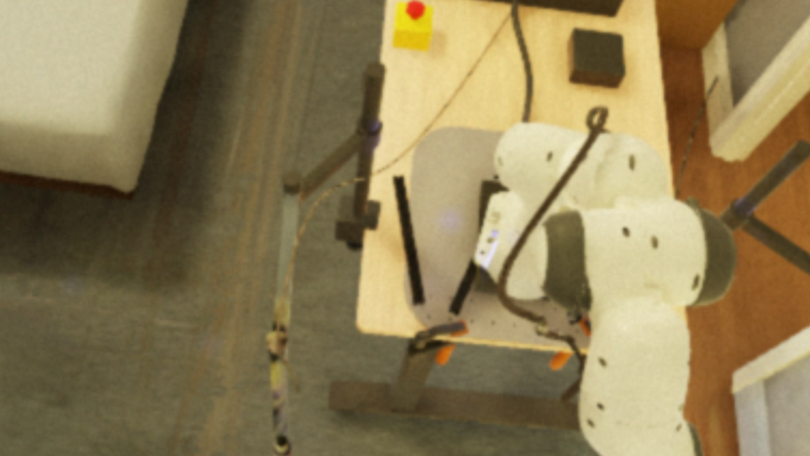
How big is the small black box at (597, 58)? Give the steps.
Physical size ≈ 12.6 cm
Edge pixels: (567, 58), (625, 58)
Size in the image = 625 − 567 = 58 px
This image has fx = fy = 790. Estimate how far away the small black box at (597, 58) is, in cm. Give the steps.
Distance = focal length × physical size ÷ size in the image = 790 × 12.6 ÷ 58 = 171.6 cm
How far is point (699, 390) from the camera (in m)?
2.291
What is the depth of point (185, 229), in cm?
228.3
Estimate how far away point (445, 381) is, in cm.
219.5
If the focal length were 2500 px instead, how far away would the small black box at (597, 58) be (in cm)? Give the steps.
Distance = focal length × physical size ÷ size in the image = 2500 × 12.6 ÷ 58 = 543.1 cm
